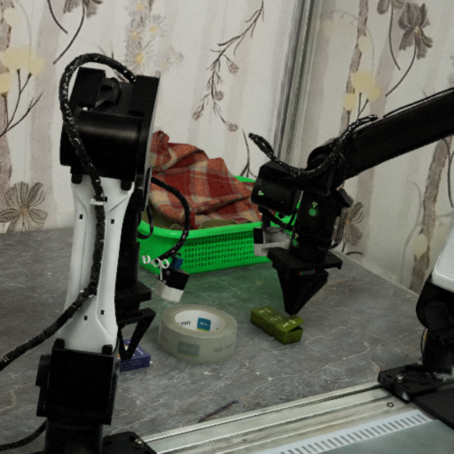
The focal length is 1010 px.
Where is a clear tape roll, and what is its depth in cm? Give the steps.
Pixel: (180, 330)
Edges: (159, 328), (234, 339)
Span in pixels = sqrt((234 - 159)^2 + (339 - 328)^2) = 76 px
Real span ≈ 11.2 cm
Distance from the camera = focal length * real span / span in pixels = 1010 * 11.2 / 76 = 148.8 cm
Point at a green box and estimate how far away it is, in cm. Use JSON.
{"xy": [287, 326], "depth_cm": 157.7}
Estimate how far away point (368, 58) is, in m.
2.01
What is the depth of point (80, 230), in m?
1.08
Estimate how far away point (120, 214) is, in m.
1.08
